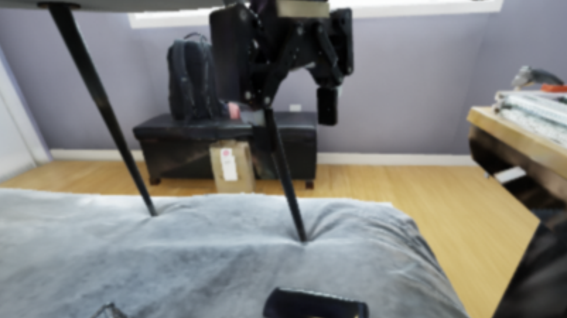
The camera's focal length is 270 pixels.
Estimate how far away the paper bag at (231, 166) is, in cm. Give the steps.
Physical size: about 25.4 cm
Endpoints: (212, 170), (252, 163)
Size in pixels = sqrt((252 - 212)^2 + (170 - 163)^2) = 41 px
Depth = focal length * physical size / size in pixels = 270 * 25.4 / 41 = 167.3 cm
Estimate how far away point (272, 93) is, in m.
0.200
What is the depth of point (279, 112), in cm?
200.9
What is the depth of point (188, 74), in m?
1.784
